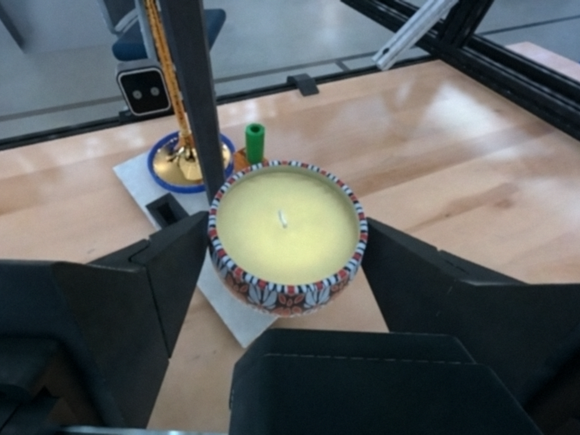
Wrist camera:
The distance from the patterned candle at pixel (282, 218) to the gold candle holder at pixel (186, 173) is 13.0 centimetres.
The camera depth at the green cylinder at pixel (257, 139) is 16.1 centimetres.
As the crow flies, the green cylinder at pixel (257, 139) to the surface at (283, 208) is 7.8 centimetres.
The camera depth at the patterned candle at pixel (282, 218) is 9.7 centimetres.
The surface at (283, 208) and the surface at (51, 344) differ in depth, and the closer of them is the surface at (51, 344).
Comparing the surface at (149, 408) with the gold candle holder at pixel (186, 173), the object at greater depth is the gold candle holder at pixel (186, 173).
